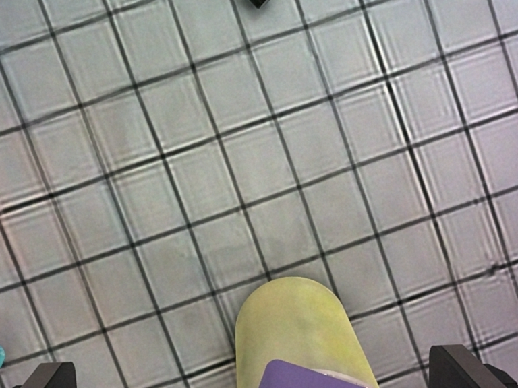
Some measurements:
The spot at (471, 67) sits 29 cm from the gripper's fingertips.
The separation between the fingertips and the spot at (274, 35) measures 27 cm.
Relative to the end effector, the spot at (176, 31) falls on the left.
